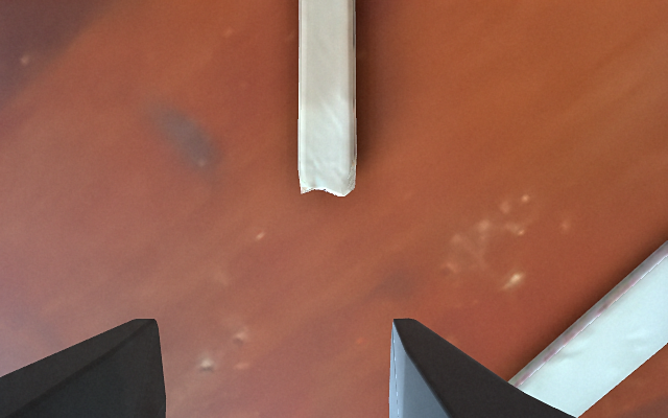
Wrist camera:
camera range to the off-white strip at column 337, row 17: 120 mm
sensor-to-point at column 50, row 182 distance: 138 mm
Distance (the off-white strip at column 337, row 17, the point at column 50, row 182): 61 mm
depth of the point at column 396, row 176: 138 mm
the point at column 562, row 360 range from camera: 150 mm
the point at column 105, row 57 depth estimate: 129 mm
